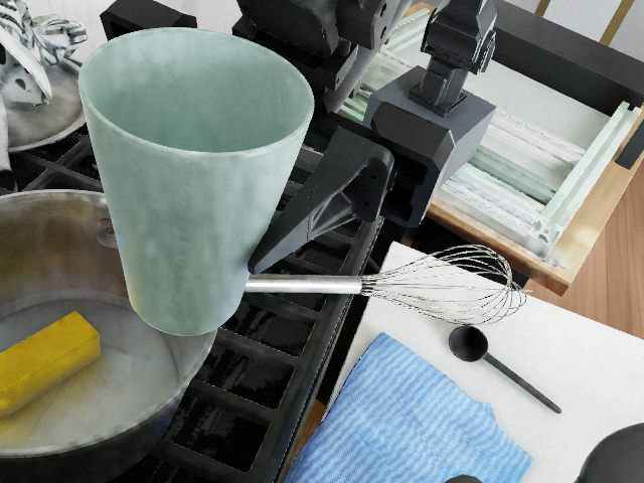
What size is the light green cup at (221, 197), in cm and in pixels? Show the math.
True size ≈ 12.2 cm
Endpoints: (179, 27), (244, 290)
Size in the image = √((244 - 179)² + (290 - 27)²) = 271 px
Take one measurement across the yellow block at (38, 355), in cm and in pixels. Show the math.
True size ≈ 3.0 cm
Endpoints: (28, 338), (52, 377)
Size in the image = √((52 - 28)² + (377 - 338)²) = 46 px
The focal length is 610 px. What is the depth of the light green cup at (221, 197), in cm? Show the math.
Depth = focal length · true size / size in the image = 610 · 12.2 / 271 = 27.5 cm
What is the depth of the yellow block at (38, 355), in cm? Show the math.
Depth = focal length · true size / size in the image = 610 · 3.0 / 46 = 39.8 cm
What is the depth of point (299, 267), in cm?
54.5
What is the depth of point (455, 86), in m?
0.830
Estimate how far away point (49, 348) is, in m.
0.400
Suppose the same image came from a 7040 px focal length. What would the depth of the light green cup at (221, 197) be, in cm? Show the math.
Depth = focal length · true size / size in the image = 7040 · 12.2 / 271 = 316.9 cm
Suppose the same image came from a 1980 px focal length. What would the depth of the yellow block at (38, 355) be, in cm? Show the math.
Depth = focal length · true size / size in the image = 1980 · 3.0 / 46 = 129.1 cm
